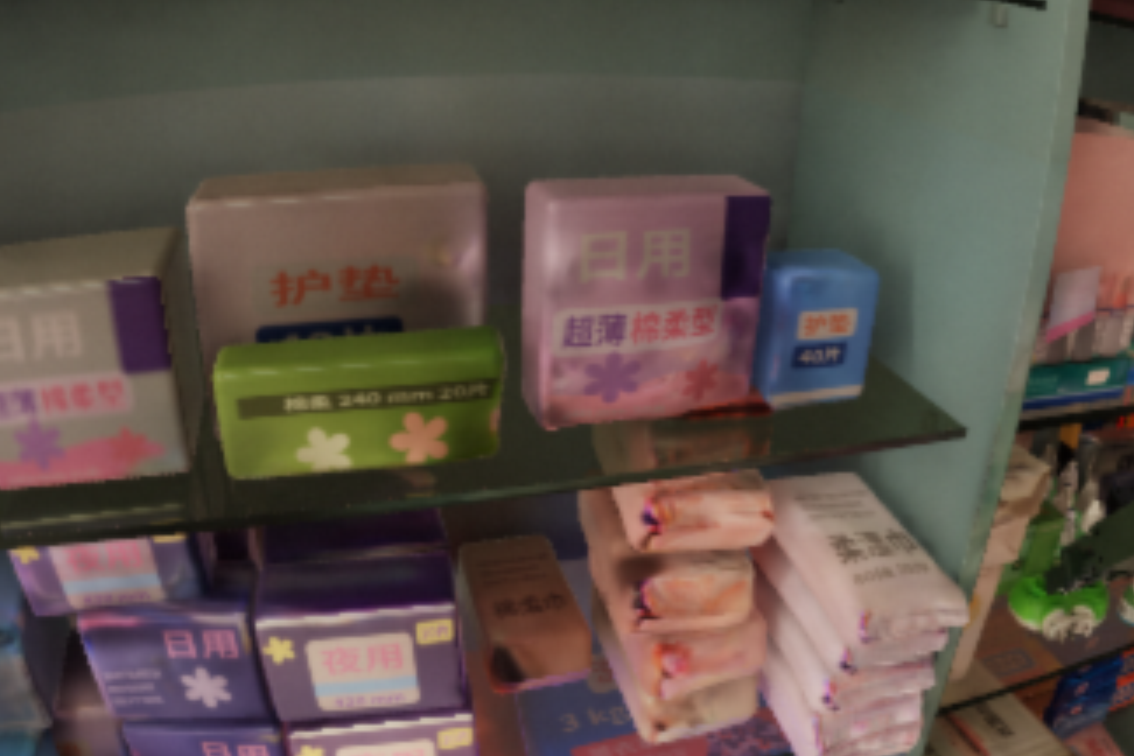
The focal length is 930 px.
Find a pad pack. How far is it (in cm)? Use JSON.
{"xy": [64, 372], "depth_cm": 45.8}
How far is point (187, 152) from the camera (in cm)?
65.2
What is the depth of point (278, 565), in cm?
59.7
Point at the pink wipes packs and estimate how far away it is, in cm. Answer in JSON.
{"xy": [708, 652], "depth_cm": 67.2}
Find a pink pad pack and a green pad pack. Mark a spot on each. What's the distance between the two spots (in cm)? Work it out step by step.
Pink pad pack: at (593, 320), depth ≈ 56.0 cm
Green pad pack: at (425, 404), depth ≈ 52.2 cm
Gap across the image ≈ 10.8 cm
Depth gap = 56.0 - 52.2 = 3.8 cm
Distance = sqrt(gap across the image^2 + depth gap^2) = sqrt(10.8^2 + 3.8^2) = 11.4 cm
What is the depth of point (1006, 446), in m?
0.609
